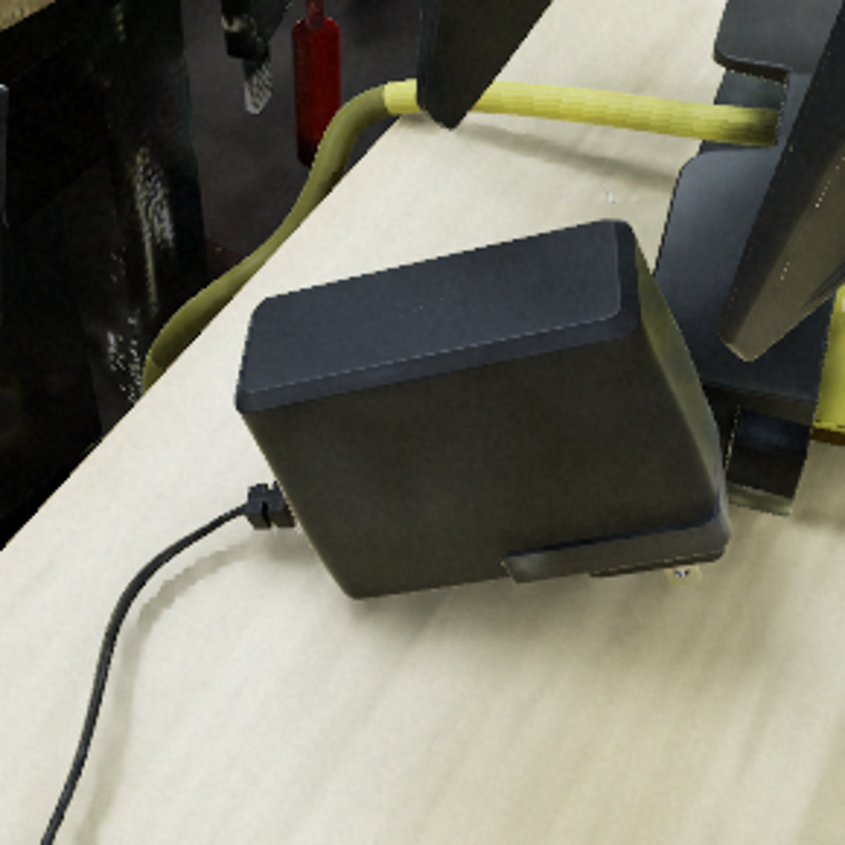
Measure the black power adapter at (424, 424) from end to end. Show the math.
Actual span ≈ 8.2 cm
Edge pixels: (256, 443), (704, 395)
Span in pixels = √((704 - 256)² + (443 - 395)²) = 451 px
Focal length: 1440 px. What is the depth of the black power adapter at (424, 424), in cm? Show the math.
Depth = focal length · actual span / span in pixels = 1440 · 8.2 / 451 = 26.2 cm
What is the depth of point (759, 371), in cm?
28.6
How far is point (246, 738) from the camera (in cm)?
27.0
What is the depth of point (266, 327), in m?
0.269
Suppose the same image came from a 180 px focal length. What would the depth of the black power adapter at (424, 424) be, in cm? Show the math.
Depth = focal length · actual span / span in pixels = 180 · 8.2 / 451 = 3.3 cm
